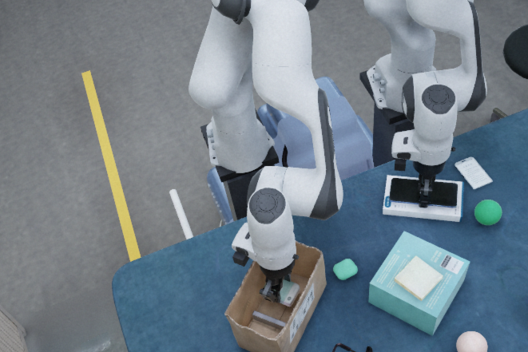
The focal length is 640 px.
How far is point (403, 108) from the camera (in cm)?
145.1
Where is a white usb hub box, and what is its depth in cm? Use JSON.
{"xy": [436, 213], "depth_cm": 157.8}
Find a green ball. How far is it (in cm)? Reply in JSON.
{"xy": [489, 213], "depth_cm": 151.9}
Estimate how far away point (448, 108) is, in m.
1.321
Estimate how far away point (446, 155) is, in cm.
143.4
